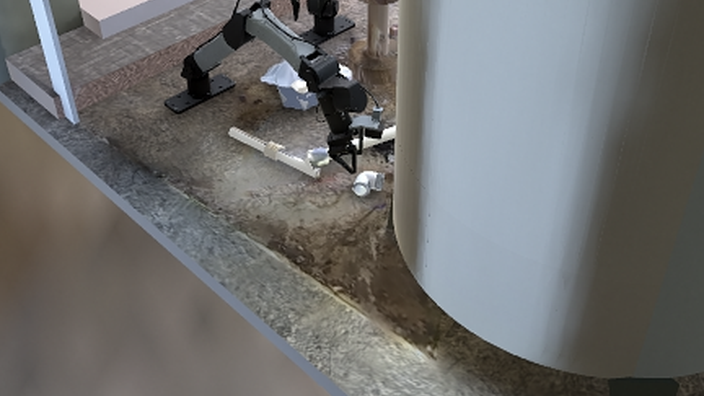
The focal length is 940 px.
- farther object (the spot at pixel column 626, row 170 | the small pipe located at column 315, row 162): small pipe located at column 315, row 162
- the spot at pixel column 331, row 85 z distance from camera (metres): 2.17
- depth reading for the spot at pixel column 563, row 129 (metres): 1.33
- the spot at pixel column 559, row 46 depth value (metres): 1.25
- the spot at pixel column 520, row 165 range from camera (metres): 1.41
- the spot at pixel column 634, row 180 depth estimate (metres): 1.34
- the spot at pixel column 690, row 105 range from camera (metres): 1.24
